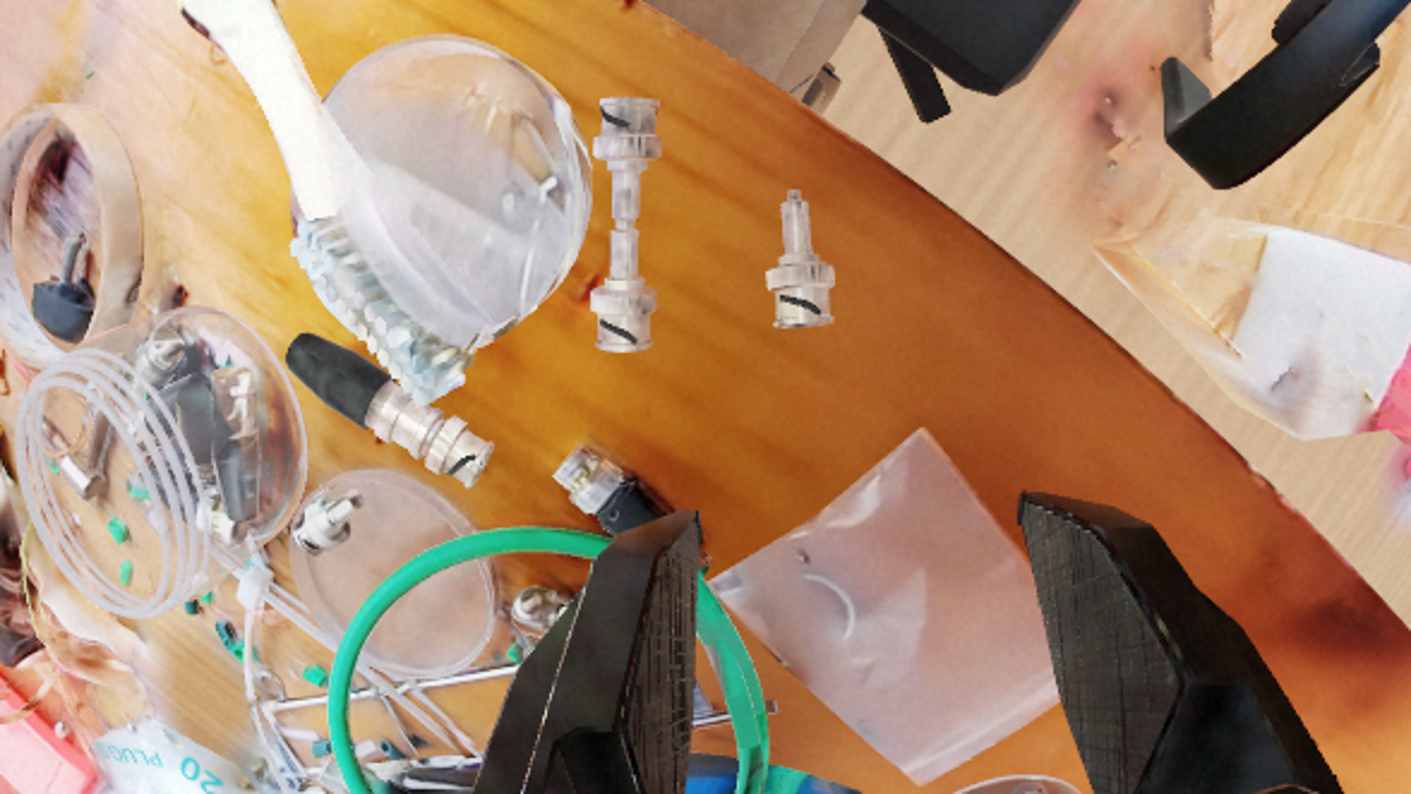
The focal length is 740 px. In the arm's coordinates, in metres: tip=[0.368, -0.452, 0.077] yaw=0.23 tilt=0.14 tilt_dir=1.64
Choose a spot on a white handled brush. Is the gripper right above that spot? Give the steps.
White handled brush: pixel (358, 238)
Where the gripper would land: (832, 371)
Offset right in the image ~ -0.096 m
Offset up in the image ~ 0.040 m
Image right, in the arm's axes = (cos(yaw), sin(yaw)) = (cos(0.23), sin(0.23)) = (0.974, 0.228)
Image up, in the arm's axes = (-sin(yaw), cos(yaw)) = (-0.228, 0.974)
Move = offset right * image right + offset up * image up = -0.096 * (0.974, 0.228) + 0.040 * (-0.228, 0.974) = (-0.103, 0.017) m
Target = tip + move = (0.368, -0.452) + (-0.103, 0.017) = (0.265, -0.435) m
Distance to move = sqrt((-0.103)**2 + 0.017**2) = 0.104 m
Lined up (within 0.02 m)? 0.104 >= 0.02, so no
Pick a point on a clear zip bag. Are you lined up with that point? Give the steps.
Clear zip bag: pixel (898, 658)
Where the gripper would land: (832, 371)
Offset right in the image ~ 0.017 m
Offset up in the image ~ -0.081 m
Image right, in the arm's axes = (cos(yaw), sin(yaw)) = (cos(0.23), sin(0.23)) = (0.974, 0.228)
Image up, in the arm's axes = (-sin(yaw), cos(yaw)) = (-0.228, 0.974)
Move = offset right * image right + offset up * image up = 0.017 * (0.974, 0.228) + (-0.081) * (-0.228, 0.974) = (0.035, -0.075) m
Target = tip + move = (0.368, -0.452) + (0.035, -0.075) = (0.403, -0.527) m
Distance to move = sqrt(0.035**2 + (-0.075)**2) = 0.083 m
Lined up (within 0.02 m)? 0.083 >= 0.02, so no
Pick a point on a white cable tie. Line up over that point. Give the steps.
White cable tie: pixel (250, 579)
Where the gripper would land: (832, 371)
Offset right in the image ~ -0.174 m
Offset up in the image ~ -0.053 m
Image right, in the arm's axes = (cos(yaw), sin(yaw)) = (cos(0.23), sin(0.23)) = (0.974, 0.228)
Image up, in the arm's axes = (-sin(yaw), cos(yaw)) = (-0.228, 0.974)
Move = offset right * image right + offset up * image up = -0.174 * (0.974, 0.228) + (-0.053) * (-0.228, 0.974) = (-0.157, -0.091) m
Target = tip + move = (0.368, -0.452) + (-0.157, -0.091) = (0.211, -0.543) m
Distance to move = sqrt((-0.157)**2 + (-0.091)**2) = 0.181 m
Lined up already (within 0.02 m)? 0.181 >= 0.02, so no
